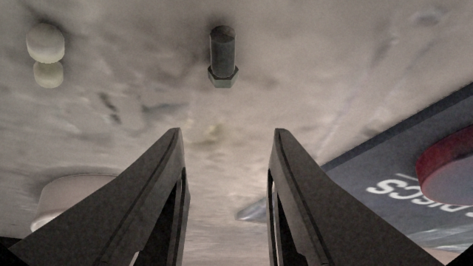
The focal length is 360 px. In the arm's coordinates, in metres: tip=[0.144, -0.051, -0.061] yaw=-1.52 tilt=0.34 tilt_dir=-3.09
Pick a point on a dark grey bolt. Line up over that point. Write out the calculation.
Dark grey bolt: pixel (222, 49)
Spot straight below the gripper: (227, 59)
Error right in the image ≈ -0.002 m
Error up in the image ≈ 0.005 m
Image right, in the arm's axes = (cos(yaw), sin(yaw)) = (cos(-1.52), sin(-1.52)) = (0.051, -0.999)
Image up, in the arm's axes = (-sin(yaw), cos(yaw)) = (0.999, 0.051)
Move = error right * image right + error up * image up = -0.002 * (0.051, -0.999) + 0.005 * (0.999, 0.051) = (0.005, 0.002) m
Target = tip + move = (0.144, -0.051) + (0.005, 0.002) = (0.149, -0.049) m
Length of the move = sqrt(0.005^2 + 0.002^2) = 0.005 m
Lined up before moving (within 0.02 m)? 0.005 < 0.02, so yes
